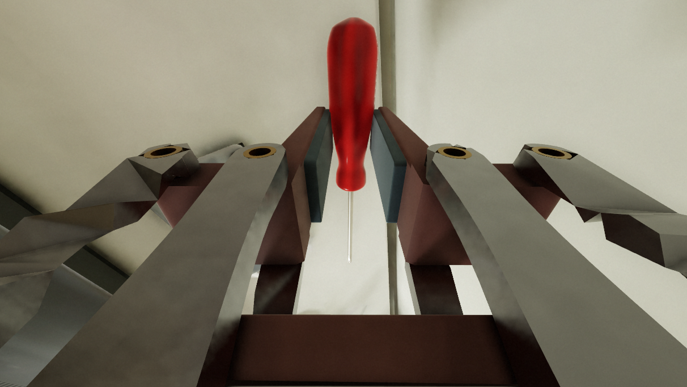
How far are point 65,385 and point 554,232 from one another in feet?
0.130

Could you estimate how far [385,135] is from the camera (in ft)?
0.220

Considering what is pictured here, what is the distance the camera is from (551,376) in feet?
0.040

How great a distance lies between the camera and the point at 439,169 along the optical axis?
34 mm

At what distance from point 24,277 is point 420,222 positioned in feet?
0.167

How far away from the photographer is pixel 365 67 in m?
0.080

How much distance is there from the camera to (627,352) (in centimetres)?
1.3

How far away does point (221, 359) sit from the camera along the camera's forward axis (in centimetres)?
1.5

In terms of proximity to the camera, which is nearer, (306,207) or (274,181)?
(274,181)

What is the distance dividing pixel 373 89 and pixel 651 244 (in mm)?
83

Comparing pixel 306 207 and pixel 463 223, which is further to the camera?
pixel 306 207

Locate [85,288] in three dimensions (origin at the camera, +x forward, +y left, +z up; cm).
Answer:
(12.9, 15.2, -5.6)

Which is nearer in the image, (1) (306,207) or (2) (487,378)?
(2) (487,378)

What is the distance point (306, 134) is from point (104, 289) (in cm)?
17.1

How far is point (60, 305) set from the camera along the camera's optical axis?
0.126 meters

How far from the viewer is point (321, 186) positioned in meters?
0.062

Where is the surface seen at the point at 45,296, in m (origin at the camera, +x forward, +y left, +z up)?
(0.121, 0.164, -0.057)
